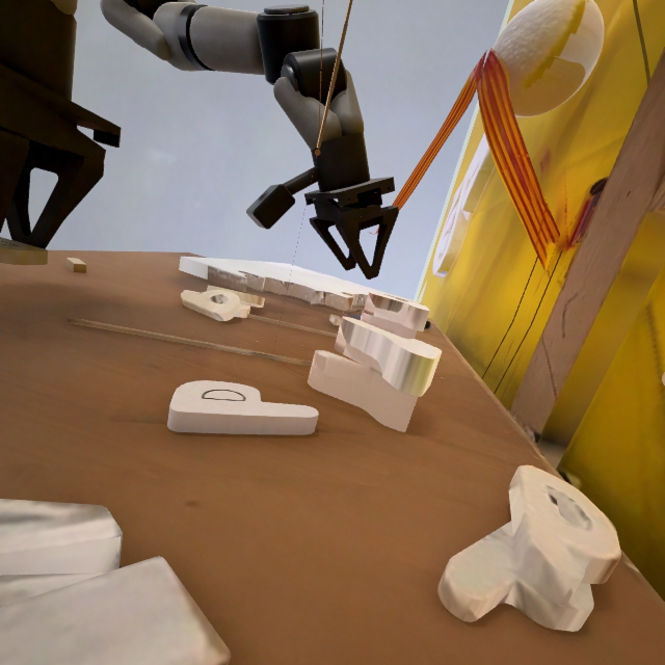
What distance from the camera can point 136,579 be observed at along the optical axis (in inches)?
2.40

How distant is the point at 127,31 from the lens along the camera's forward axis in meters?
0.431

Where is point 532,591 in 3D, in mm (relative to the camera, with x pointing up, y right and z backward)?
(-72, 56, -91)

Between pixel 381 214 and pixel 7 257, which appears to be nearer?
pixel 7 257

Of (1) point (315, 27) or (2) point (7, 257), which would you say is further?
(1) point (315, 27)

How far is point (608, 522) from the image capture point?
0.114m

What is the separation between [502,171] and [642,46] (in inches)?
4.54

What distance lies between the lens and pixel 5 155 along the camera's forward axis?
0.168 metres

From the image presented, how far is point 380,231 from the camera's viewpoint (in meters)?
0.356

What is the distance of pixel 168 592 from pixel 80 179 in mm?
252

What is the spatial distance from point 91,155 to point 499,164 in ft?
1.093

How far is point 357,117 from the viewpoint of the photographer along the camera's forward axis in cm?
32.2

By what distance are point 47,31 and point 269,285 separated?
30.4 cm

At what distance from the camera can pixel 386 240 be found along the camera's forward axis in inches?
14.05

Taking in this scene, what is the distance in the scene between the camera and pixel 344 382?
189 millimetres

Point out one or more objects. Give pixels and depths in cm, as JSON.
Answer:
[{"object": "striped ribbon", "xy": [495, 94], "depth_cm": 31.4}, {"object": "large white foam sheet", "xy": [278, 278], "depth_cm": 46.2}]

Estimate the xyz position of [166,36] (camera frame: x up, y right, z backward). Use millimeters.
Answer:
(383, -215, -421)

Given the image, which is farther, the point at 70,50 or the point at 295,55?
the point at 295,55
